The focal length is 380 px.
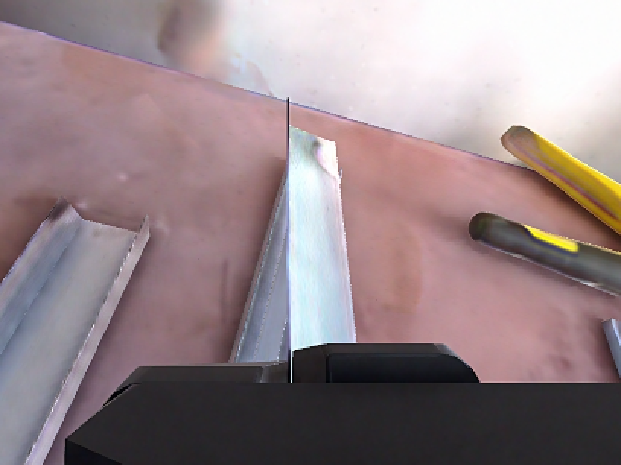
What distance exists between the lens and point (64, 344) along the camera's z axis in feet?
0.58

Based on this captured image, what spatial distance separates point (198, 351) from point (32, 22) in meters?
1.24

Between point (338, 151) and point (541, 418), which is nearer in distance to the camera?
point (541, 418)

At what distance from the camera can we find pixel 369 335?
0.22 meters

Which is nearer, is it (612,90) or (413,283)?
(413,283)

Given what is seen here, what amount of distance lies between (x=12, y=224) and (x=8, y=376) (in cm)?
8.4

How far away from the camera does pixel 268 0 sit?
834 millimetres

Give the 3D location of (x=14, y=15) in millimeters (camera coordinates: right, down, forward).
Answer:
(-828, -606, 952)

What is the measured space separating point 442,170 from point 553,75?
0.82 metres

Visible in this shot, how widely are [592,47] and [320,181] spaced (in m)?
0.96

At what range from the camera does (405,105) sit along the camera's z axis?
1023mm

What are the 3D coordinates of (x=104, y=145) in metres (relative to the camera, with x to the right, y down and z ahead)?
(-0.141, -0.060, 0.243)

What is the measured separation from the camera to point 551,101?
954 millimetres

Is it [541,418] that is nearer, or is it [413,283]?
[541,418]

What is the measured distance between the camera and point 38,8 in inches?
36.37

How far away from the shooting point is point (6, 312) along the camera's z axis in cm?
16.9

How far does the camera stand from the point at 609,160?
1081 mm
